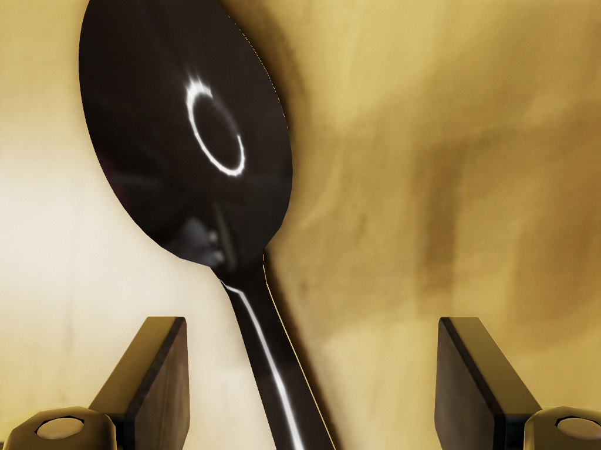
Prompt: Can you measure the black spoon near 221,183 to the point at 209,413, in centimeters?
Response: Close to 4.9 centimeters.

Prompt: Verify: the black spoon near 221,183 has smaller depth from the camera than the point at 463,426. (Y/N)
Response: N

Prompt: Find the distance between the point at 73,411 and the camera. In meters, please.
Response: Depth: 0.082 meters.

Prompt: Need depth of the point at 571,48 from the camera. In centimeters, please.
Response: It's about 12.9 centimeters away.

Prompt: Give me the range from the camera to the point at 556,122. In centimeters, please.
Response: Roughly 13.2 centimeters from the viewpoint.

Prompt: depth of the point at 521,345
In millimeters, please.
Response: Estimated at 143 millimeters.

